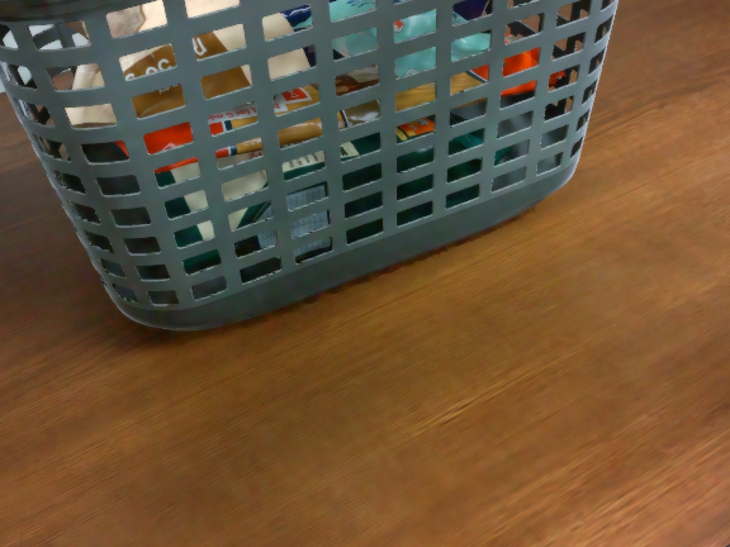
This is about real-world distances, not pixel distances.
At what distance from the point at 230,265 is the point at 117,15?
160mm

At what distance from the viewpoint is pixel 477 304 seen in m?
0.59

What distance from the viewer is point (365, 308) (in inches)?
23.28

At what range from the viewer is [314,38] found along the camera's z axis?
0.46m

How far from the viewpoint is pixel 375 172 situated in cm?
55.8

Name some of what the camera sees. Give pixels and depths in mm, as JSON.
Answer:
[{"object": "grey plastic basket", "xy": [141, 281], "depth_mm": 522}]

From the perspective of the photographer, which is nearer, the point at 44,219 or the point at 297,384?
the point at 297,384

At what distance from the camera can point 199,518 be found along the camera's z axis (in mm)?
477

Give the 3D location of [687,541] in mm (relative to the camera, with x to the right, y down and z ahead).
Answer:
(161, 134, 445)

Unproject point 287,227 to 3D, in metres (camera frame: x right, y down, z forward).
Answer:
(-0.047, -0.028, 0.531)

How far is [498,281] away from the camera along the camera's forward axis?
23.66 inches

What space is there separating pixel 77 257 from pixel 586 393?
1.243 feet

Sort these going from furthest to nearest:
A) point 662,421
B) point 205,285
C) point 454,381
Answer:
point 205,285
point 454,381
point 662,421

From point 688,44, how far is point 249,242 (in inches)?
19.94

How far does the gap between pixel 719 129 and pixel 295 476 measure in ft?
1.50

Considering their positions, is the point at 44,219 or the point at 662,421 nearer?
the point at 662,421

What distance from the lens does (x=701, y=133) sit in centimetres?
71.6

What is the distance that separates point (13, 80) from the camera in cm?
58.1
